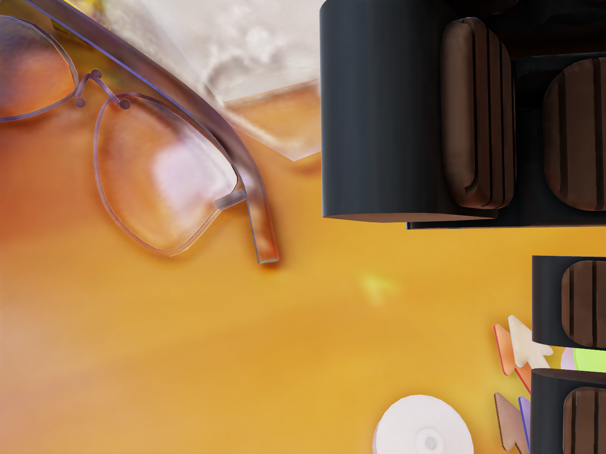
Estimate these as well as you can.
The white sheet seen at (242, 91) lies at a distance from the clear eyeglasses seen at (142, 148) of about 44 mm.
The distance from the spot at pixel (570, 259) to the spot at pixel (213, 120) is 105 mm.
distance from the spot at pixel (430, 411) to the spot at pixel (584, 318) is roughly 46 mm
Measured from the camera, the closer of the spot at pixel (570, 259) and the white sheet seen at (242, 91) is the spot at pixel (570, 259).
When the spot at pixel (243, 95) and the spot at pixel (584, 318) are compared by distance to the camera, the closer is the spot at pixel (584, 318).
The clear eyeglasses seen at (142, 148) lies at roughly 170 mm from the camera.
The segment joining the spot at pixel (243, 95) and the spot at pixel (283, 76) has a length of 18 mm.
